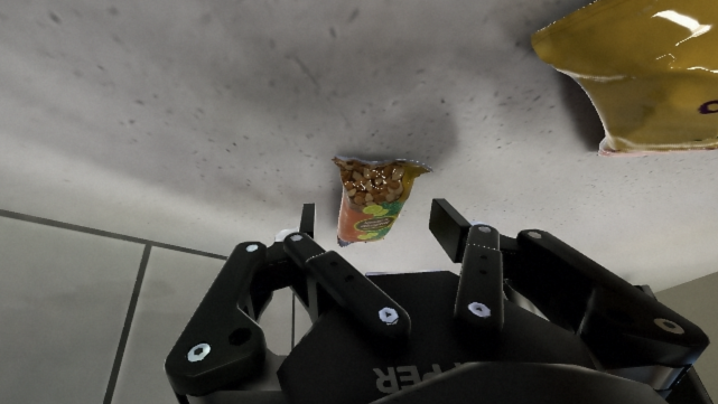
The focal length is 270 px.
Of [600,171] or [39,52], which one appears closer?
[39,52]

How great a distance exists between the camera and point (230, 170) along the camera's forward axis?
0.16 metres

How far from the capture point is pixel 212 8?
3.21 inches

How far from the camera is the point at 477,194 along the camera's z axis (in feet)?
0.72

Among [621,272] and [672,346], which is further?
[621,272]

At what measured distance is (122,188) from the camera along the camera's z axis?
0.16 m

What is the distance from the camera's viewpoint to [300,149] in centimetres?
14.8

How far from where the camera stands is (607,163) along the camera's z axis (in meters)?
0.20

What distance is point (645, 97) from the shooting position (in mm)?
98

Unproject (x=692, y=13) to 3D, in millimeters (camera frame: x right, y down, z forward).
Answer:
(88, -50, 81)

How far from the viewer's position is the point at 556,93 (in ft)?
0.43

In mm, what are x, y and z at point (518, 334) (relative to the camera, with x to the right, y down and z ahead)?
(43, 36, 78)

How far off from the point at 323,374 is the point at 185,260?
0.900ft

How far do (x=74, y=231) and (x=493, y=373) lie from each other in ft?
1.00

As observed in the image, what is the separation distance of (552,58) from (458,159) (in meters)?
0.08

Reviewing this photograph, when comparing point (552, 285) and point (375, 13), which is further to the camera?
point (552, 285)

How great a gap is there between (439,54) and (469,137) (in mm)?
59
